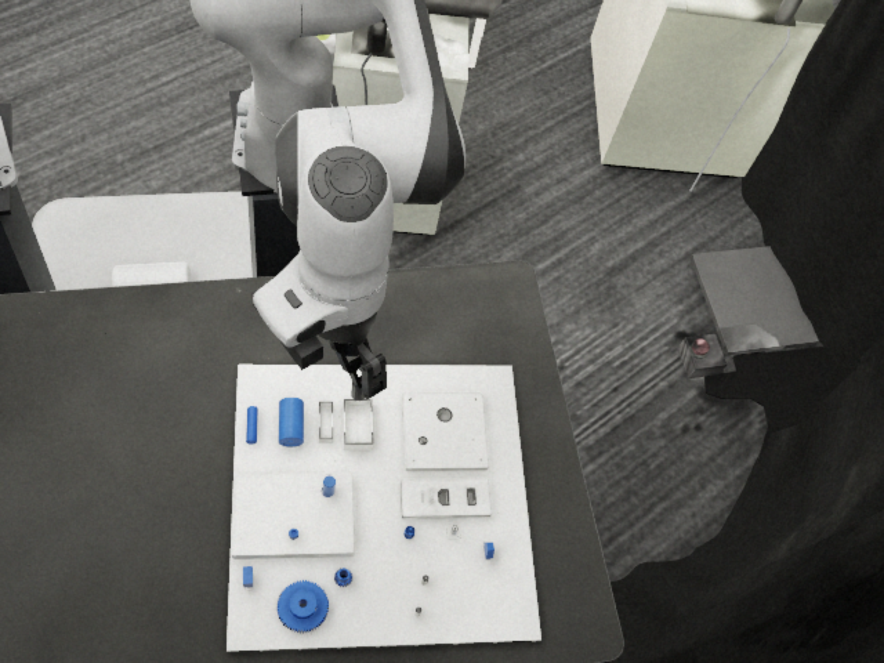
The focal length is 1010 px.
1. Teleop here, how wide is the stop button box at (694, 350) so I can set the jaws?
Approx. 0.3 feet
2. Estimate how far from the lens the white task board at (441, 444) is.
Approx. 4.5 feet
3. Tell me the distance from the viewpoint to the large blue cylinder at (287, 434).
Approx. 4.3 feet
